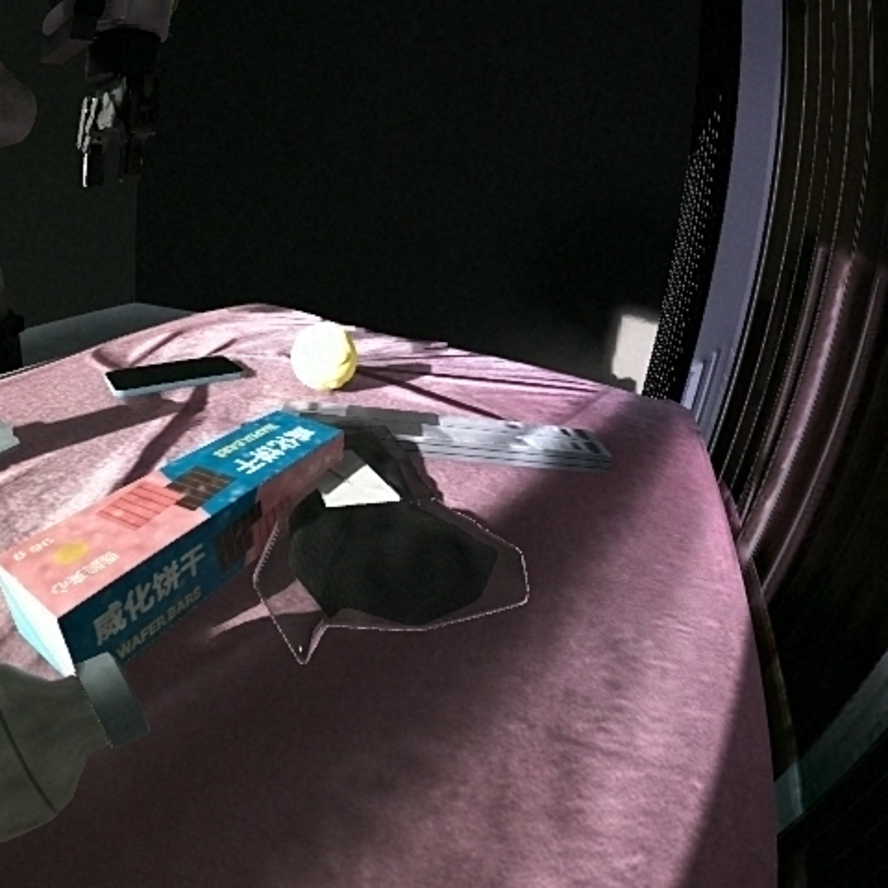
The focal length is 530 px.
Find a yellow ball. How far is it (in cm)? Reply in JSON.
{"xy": [320, 346], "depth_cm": 50.5}
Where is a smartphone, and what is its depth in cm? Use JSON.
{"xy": [215, 363], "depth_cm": 57.2}
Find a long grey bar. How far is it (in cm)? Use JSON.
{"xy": [535, 448], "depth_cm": 42.9}
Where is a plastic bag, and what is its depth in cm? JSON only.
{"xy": [326, 570], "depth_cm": 24.8}
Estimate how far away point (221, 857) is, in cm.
13.4
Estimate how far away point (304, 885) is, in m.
0.13
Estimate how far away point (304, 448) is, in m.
0.32
